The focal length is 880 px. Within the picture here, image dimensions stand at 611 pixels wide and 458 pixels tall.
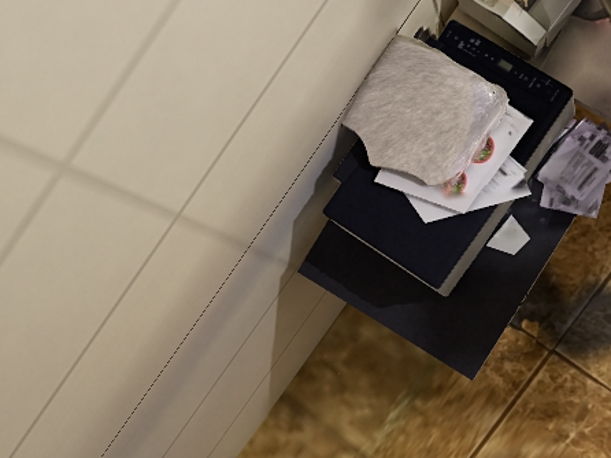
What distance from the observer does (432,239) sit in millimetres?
1660

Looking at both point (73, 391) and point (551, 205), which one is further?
point (551, 205)

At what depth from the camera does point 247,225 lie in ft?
5.347

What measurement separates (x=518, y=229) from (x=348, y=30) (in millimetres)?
555

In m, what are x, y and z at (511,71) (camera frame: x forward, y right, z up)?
(1.673, 0.383, 0.290)

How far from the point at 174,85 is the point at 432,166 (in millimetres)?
627

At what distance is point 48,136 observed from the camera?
0.996 m

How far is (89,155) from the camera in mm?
1084

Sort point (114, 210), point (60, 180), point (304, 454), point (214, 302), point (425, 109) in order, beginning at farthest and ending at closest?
point (304, 454) > point (214, 302) > point (425, 109) > point (114, 210) > point (60, 180)

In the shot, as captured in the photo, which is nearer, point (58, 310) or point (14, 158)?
point (14, 158)

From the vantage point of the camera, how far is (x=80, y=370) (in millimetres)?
1408

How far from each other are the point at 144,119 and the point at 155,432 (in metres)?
0.952

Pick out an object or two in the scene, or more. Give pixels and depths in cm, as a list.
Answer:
- white sheets (487, 174): 163.6 cm
- black printer (385, 215): 169.0 cm
- crumpled plastic wrapping (450, 106): 157.5 cm

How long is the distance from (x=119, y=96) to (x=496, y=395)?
1708 millimetres

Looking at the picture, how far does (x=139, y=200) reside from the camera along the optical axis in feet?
4.092

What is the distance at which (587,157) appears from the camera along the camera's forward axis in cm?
175.9

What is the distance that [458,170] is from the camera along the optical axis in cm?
162.7

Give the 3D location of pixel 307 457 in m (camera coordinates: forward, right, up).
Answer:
(2.572, 0.006, -0.673)
